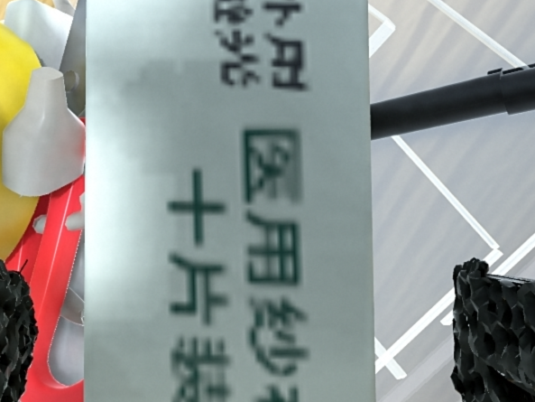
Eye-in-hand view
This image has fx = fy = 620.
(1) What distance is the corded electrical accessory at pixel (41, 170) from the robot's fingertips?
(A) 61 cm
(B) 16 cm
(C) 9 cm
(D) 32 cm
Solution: C
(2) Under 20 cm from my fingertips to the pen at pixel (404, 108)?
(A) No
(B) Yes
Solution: B
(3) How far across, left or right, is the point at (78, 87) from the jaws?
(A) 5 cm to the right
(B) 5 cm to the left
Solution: B
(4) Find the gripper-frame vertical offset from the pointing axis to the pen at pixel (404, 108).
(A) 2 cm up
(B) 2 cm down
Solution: A
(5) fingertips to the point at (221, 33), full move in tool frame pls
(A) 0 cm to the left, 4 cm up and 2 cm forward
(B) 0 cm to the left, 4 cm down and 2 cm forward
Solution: A
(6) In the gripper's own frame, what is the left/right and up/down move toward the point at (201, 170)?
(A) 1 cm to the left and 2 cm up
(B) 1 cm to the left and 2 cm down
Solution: A
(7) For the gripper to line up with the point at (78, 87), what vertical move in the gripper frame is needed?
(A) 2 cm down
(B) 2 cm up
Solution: B
